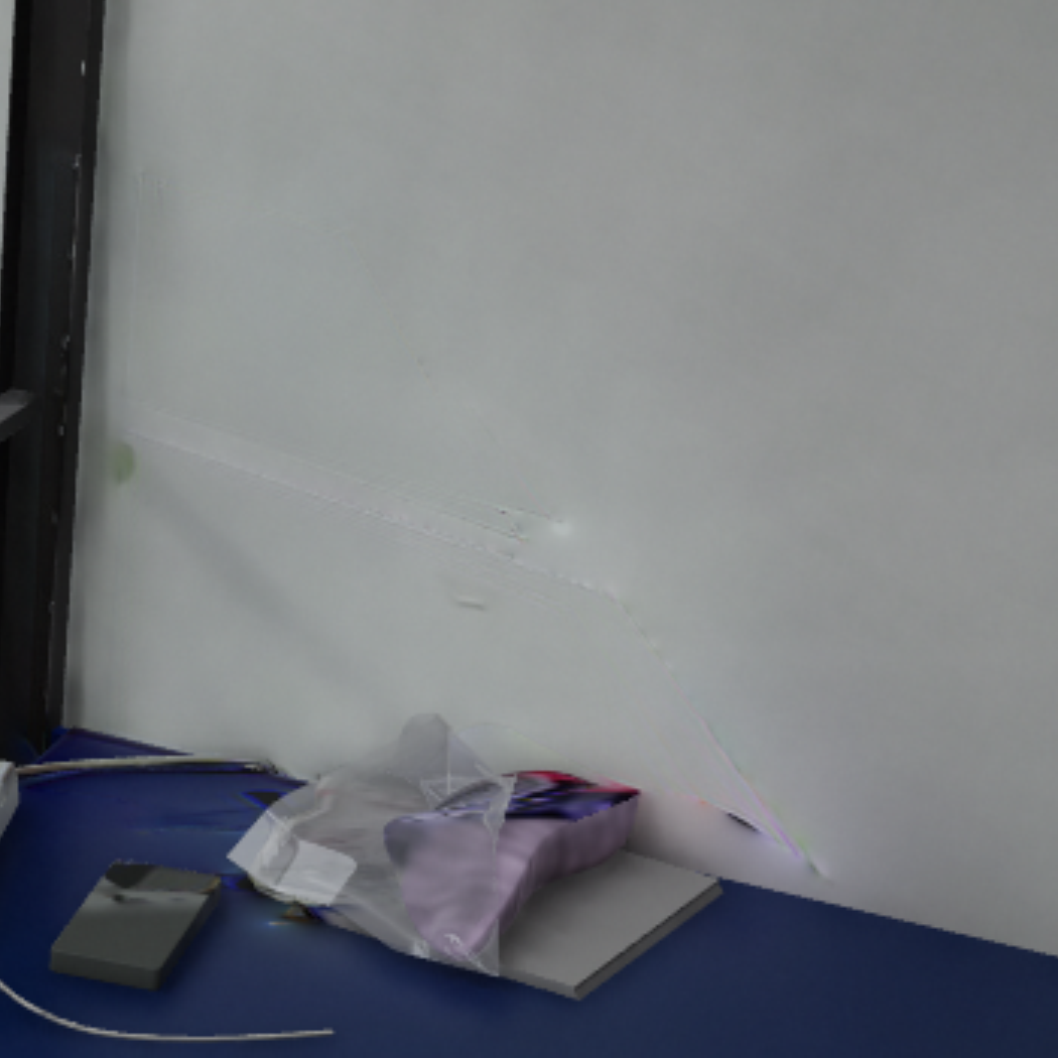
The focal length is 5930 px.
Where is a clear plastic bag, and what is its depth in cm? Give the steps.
Pixel: (327, 853)
Opposite edges: (302, 788), (673, 929)
Span in pixels = sqrt((673 - 302)**2 + (929 - 788)**2) = 397 px
Real span ~ 24.7 cm
Depth = focal length * real span / span in pixels = 5930 * 24.7 / 397 = 368.9 cm
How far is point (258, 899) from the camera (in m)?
3.697
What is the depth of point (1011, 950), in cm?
368.8
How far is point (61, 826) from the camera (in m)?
3.781
